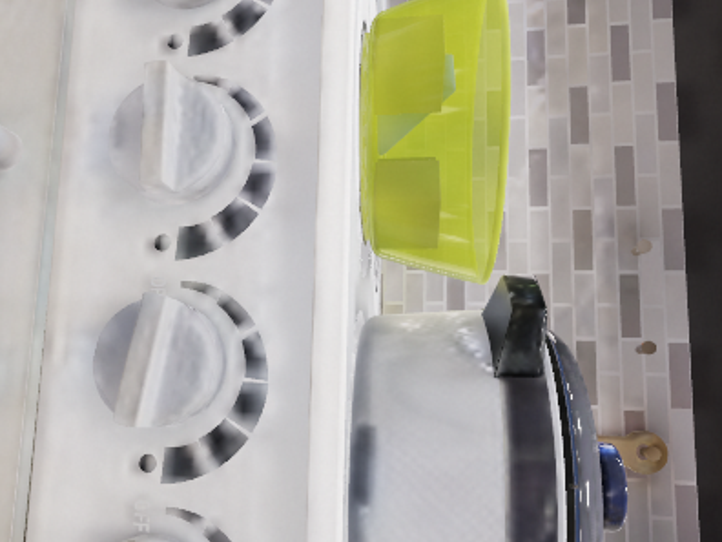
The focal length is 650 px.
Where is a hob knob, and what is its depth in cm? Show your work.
Pixel: (134, 373)
Opposite edges: (92, 359), (227, 359)
Size in pixels = 227 − 92 = 135 px
True size ≈ 4.1 cm
Depth = focal length × true size ÷ size in pixels = 650 × 4.1 ÷ 135 = 19.7 cm
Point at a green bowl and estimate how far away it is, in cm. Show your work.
Pixel: (409, 53)
Opposite edges: (359, 127), (510, 127)
Size in pixels = 510 − 359 = 151 px
True size ≈ 5.2 cm
Depth = focal length × true size ÷ size in pixels = 650 × 5.2 ÷ 151 = 22.4 cm
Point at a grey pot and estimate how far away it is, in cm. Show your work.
Pixel: (438, 413)
Opposite edges: (348, 474), (565, 474)
Size in pixels = 565 − 348 = 217 px
True size ≈ 6.0 cm
Depth = focal length × true size ÷ size in pixels = 650 × 6.0 ÷ 217 = 18.0 cm
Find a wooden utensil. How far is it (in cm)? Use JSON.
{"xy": [624, 449], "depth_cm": 41.4}
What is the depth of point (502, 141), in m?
0.204
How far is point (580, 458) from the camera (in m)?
0.185
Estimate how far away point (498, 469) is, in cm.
18.3
